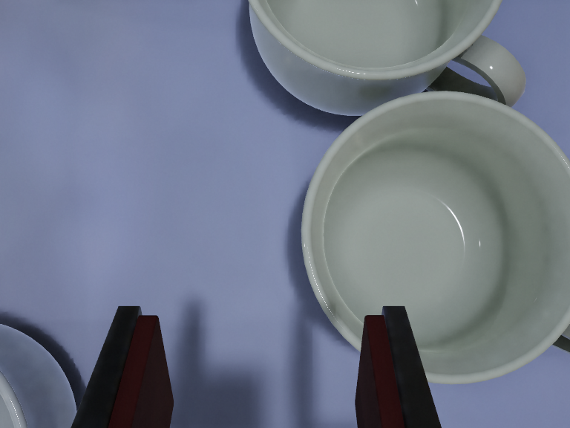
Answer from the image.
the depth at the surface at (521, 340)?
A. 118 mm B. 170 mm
B
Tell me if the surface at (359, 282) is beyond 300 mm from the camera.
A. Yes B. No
B
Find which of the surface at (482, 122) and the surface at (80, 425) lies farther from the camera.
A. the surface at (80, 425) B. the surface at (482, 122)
B
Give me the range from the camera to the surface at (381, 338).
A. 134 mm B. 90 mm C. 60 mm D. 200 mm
B
